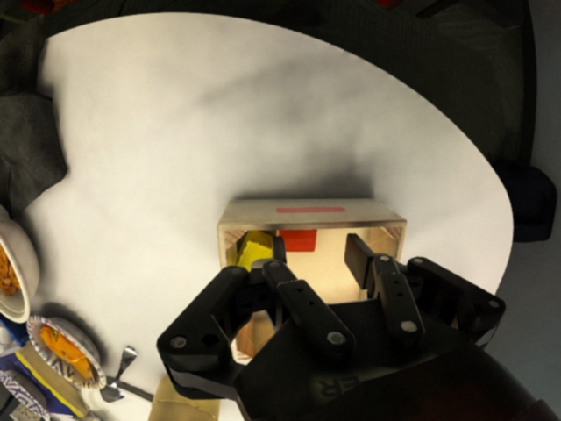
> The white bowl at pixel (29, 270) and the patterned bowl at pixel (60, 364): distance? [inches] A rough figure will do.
approx. 8 in
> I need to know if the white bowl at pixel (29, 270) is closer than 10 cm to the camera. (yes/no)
no
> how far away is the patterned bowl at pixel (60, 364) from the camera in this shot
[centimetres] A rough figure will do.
approx. 25 cm
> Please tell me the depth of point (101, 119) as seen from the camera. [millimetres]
approx. 185 mm
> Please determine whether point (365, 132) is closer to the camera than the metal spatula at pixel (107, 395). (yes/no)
yes
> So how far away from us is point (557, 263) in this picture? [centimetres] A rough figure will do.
approx. 70 cm
